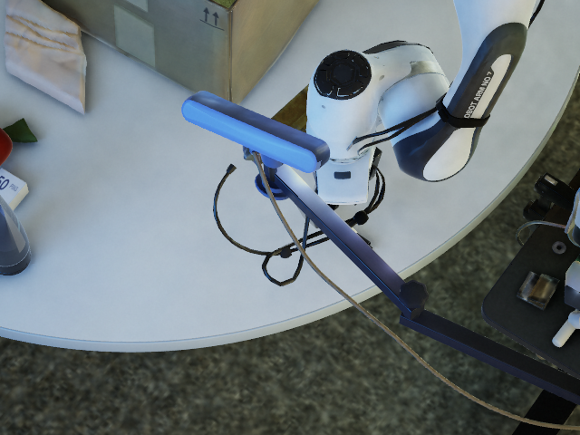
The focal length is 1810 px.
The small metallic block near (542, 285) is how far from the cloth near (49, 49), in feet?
2.6
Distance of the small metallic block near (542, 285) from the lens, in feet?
8.0
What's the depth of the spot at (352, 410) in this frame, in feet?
10.4
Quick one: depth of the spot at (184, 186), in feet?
8.4
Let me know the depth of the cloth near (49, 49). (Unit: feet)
8.6
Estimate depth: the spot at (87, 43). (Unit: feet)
8.7
